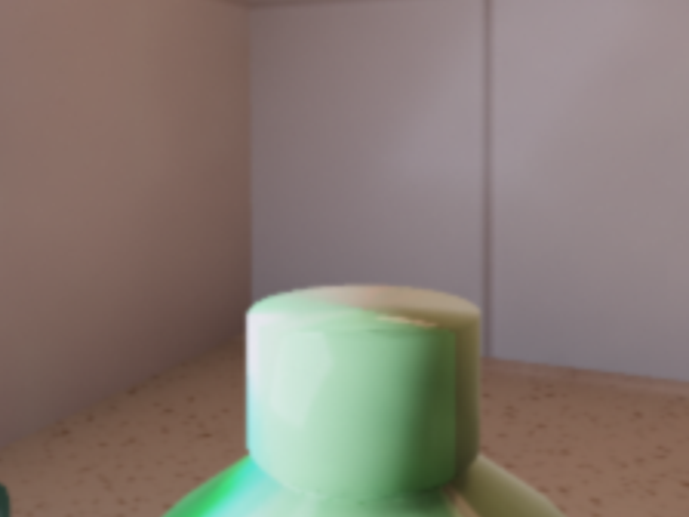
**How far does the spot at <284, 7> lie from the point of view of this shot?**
~87.2 cm

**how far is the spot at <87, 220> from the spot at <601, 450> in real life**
~47.1 cm

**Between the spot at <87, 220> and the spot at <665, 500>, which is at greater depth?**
the spot at <87, 220>

